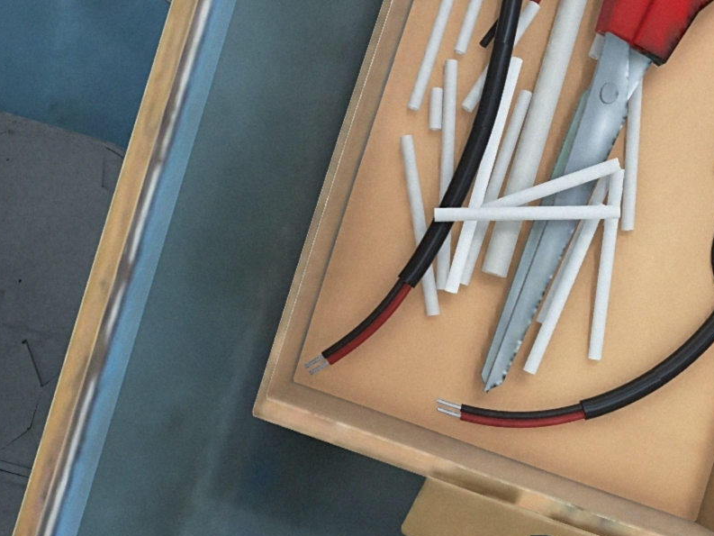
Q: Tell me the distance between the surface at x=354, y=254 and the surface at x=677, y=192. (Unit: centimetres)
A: Close to 9.4 cm.
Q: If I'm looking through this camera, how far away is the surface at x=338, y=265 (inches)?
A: 9.9 in, roughly.
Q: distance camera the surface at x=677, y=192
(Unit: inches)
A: Depth: 9.7 in.
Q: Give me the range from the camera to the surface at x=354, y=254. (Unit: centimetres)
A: About 25.1 cm.
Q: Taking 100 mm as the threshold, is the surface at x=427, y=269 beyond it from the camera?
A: Yes.
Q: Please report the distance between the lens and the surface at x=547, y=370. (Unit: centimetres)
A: Around 24.7 cm.
